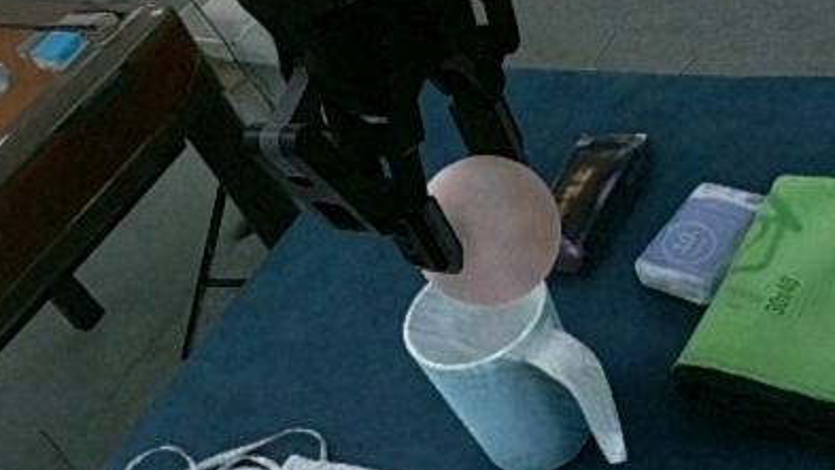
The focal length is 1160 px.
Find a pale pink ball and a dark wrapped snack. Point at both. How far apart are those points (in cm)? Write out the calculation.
Pale pink ball: at (515, 262), depth ≈ 45.4 cm
Dark wrapped snack: at (598, 200), depth ≈ 73.4 cm
Offset in the image plane ≈ 8.9 cm
Depth offset = 73.4 - 45.4 = 28.0 cm
Distance = √(offset in the image plane² + depth offset²) = √(8.9² + 28.0²) = 29.4 cm
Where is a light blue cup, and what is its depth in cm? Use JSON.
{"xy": [530, 415], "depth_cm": 58.8}
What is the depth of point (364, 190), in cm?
39.9
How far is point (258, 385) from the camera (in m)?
0.77
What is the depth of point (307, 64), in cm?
37.8
